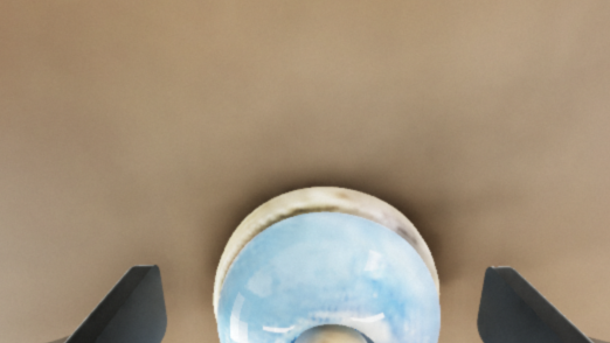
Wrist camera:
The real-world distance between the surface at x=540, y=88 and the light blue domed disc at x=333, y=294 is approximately 0.079 m.
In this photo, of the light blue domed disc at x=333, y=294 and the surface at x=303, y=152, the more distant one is the surface at x=303, y=152.
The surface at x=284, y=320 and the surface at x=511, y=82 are 0.086 m apart.
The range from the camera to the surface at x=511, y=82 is 0.095 m.
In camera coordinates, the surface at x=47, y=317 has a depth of 0.115 m.
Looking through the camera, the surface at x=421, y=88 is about 0.095 m away.
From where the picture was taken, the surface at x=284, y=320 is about 0.076 m away.
